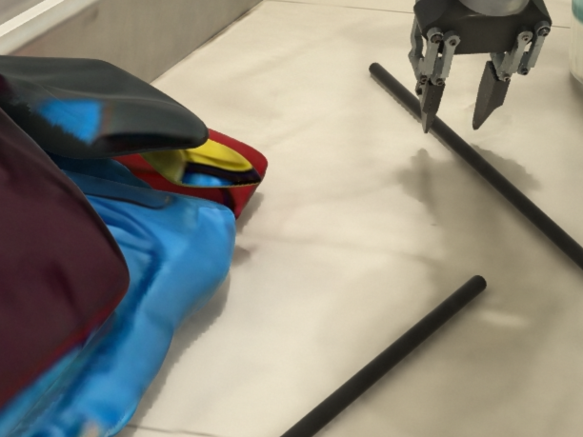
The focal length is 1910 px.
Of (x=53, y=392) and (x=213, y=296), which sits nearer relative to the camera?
(x=53, y=392)

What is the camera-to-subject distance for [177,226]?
3.595 ft

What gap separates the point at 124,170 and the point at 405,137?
31.4 centimetres

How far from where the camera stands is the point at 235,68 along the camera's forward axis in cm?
156.7

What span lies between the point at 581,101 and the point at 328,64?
0.718 ft

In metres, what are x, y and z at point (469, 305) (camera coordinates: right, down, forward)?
(0.104, 0.051, 1.117)

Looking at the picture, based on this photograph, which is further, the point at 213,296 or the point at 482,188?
the point at 482,188

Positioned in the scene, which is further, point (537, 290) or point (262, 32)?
point (262, 32)

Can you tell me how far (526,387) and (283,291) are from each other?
182mm

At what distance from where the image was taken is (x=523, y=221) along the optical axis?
1244 mm

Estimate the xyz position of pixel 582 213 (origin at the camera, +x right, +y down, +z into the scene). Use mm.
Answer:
(191, -3, 1258)

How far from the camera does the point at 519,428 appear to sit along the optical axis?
3.184 ft

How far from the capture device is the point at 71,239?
0.971 metres

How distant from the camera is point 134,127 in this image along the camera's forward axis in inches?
42.82

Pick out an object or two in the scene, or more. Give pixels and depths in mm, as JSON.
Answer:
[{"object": "black rod", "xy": [544, 225], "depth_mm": 1217}, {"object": "grey cloth", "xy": [33, 98], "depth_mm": 1115}]

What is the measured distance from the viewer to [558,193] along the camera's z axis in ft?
4.243

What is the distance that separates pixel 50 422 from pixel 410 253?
337 mm

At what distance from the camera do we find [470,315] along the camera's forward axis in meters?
1.103
